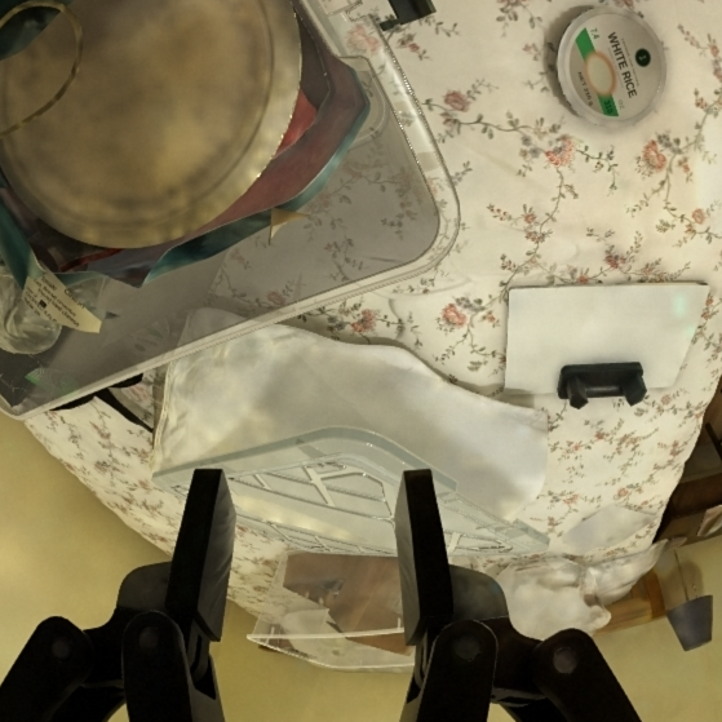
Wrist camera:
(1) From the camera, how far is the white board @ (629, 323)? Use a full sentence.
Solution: Measured from the camera, the white board @ (629, 323) is 51 centimetres away.
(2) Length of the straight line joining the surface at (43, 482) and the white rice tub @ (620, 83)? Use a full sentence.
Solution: The real-world distance between the surface at (43, 482) and the white rice tub @ (620, 83) is approximately 148 centimetres.
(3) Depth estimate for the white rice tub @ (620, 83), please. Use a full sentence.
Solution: The range from the camera to the white rice tub @ (620, 83) is 29 centimetres.
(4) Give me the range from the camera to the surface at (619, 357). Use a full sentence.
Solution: The z-distance from the camera to the surface at (619, 357) is 55 centimetres.
